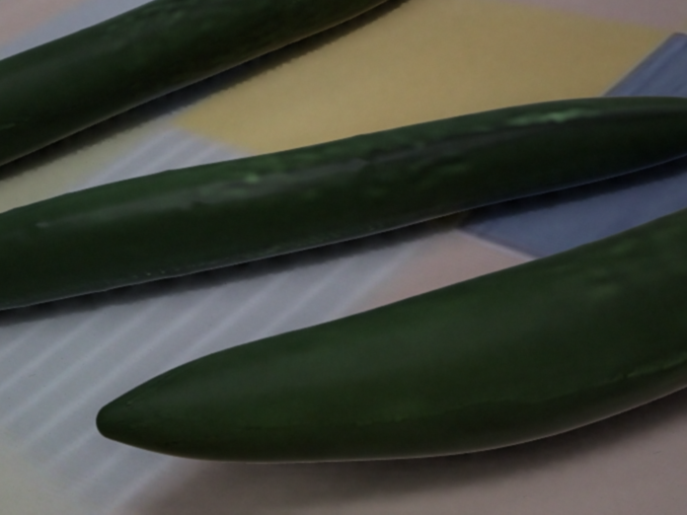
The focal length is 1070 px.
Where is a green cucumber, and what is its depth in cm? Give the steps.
Pixel: (430, 370)
Opposite edges: (418, 294), (469, 452)
Span in pixels = √((469 − 418)² + (452 − 294)²) = 166 px
Real span ≈ 3.9 cm
Distance = focal length × real span / span in pixels = 1070 × 3.9 / 166 = 25.1 cm
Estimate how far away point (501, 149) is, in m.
0.330
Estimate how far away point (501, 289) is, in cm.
25.3
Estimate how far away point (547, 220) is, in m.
0.336
